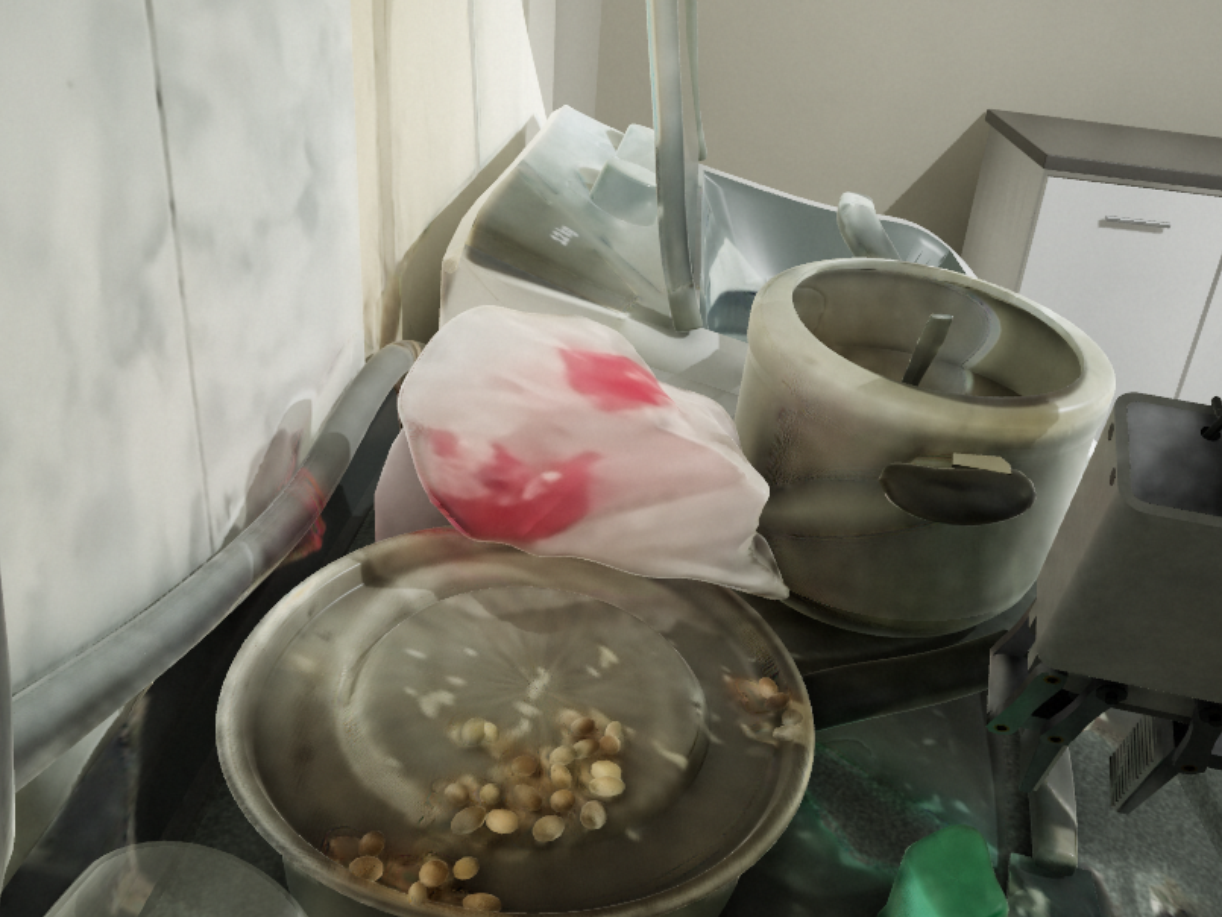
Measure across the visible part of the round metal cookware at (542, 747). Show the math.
Real span ≈ 21.6 cm
Opposite edges: (226, 677), (799, 804)
Apparent span = sqrt((799 - 226)^2 + (804 - 677)^2) = 587 px
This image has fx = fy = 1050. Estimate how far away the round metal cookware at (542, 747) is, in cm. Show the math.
Depth = focal length * real span / apparent span = 1050 * 21.6 / 587 = 38.6 cm
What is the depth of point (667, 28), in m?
0.667
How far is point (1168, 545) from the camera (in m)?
0.289
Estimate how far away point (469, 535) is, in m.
0.462
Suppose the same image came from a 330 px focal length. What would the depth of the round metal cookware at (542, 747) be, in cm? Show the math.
Depth = focal length * real span / apparent span = 330 * 21.6 / 587 = 12.1 cm
